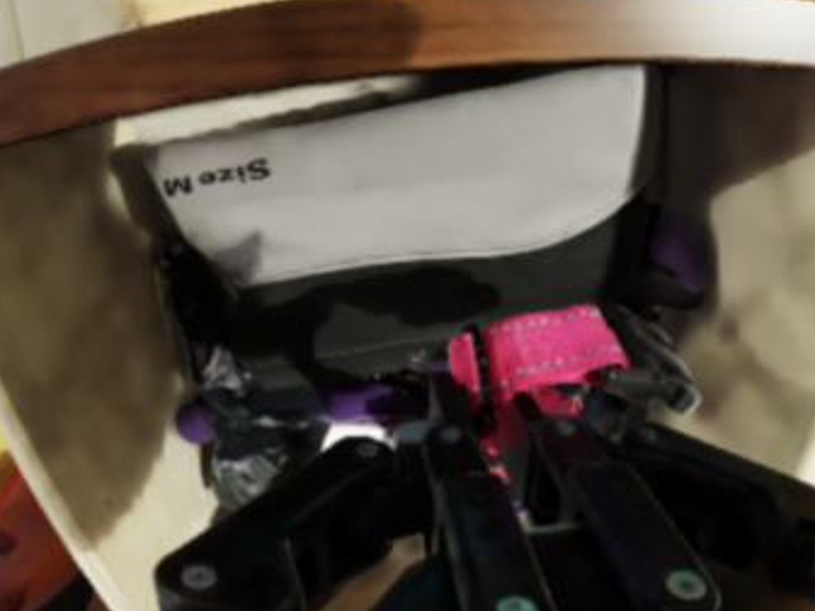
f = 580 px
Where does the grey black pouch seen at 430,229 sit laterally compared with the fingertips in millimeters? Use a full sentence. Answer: I need to move sideways to line up with the grey black pouch seen at 430,229, and the move is 8 mm to the left.
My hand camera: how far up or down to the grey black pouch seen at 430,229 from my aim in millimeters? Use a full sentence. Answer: In the eye-in-hand camera, the up/down gap between the gripper's aim and the grey black pouch seen at 430,229 is 44 mm up.
